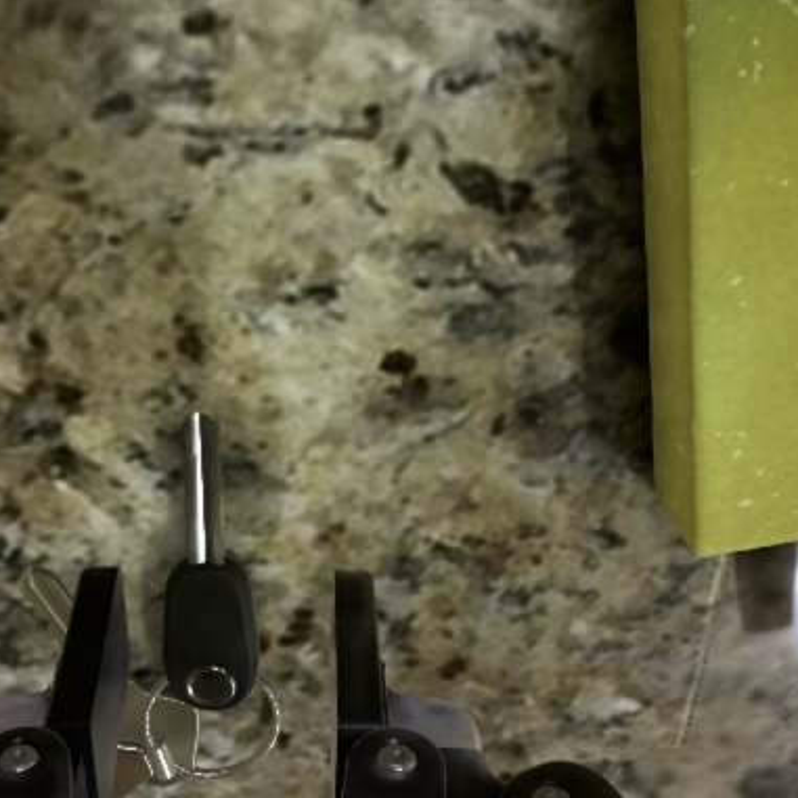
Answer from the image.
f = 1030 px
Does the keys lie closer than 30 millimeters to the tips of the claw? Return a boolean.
false

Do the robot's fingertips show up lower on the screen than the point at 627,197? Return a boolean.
true

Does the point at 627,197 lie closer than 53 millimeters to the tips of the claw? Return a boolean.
false

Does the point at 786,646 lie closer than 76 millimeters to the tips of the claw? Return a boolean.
false

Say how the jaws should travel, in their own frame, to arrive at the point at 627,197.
right by 63 millimeters, up by 65 millimeters and forward by 20 millimeters

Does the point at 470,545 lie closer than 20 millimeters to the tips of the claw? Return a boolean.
false

